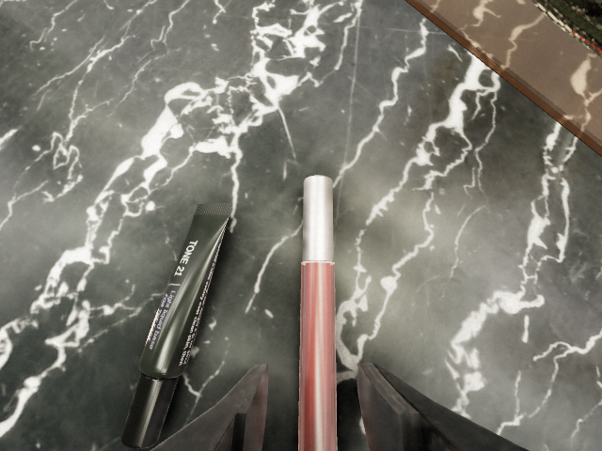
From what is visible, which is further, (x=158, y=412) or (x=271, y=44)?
(x=271, y=44)

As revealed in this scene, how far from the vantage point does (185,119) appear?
0.15 metres

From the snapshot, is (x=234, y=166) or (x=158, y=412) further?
(x=234, y=166)

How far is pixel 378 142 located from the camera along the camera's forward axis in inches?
5.85

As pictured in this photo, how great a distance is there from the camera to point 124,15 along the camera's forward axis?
0.17 m

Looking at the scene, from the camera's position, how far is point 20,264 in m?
0.13

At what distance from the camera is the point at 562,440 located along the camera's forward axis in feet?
0.38

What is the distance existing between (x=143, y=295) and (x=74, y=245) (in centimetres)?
4.3

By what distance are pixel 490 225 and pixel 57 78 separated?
24.9cm

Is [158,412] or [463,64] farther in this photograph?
[463,64]

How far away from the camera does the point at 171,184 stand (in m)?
0.14

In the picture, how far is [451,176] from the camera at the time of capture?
144mm

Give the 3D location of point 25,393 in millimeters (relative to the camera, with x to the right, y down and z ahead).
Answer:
(-118, 72, 119)

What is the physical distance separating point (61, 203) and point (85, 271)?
0.04 m

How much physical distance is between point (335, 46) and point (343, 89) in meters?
0.03

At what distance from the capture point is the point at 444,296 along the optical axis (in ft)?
0.42

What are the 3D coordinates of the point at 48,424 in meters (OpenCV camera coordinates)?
(-0.106, 0.083, 0.116)
